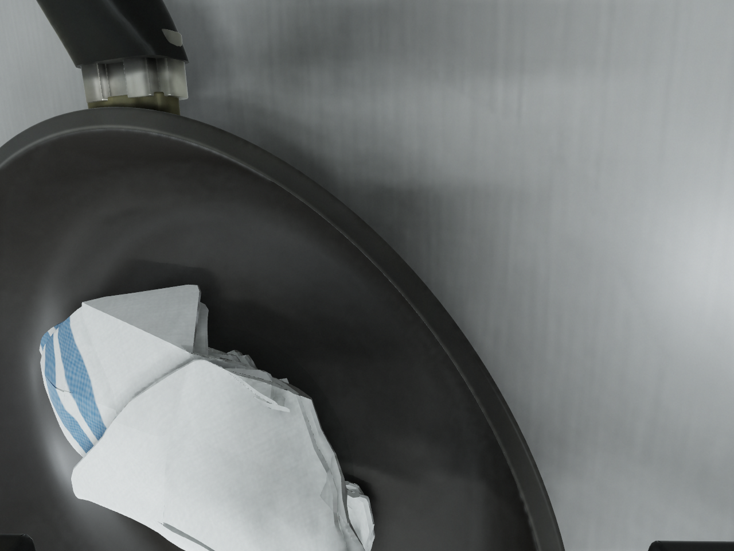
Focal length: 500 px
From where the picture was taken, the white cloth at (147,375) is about 192 mm away.
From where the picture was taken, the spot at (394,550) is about 219 mm away.
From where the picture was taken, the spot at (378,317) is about 196 mm away.
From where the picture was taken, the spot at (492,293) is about 178 mm away.
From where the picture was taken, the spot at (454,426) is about 192 mm away.
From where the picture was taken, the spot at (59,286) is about 266 mm away.
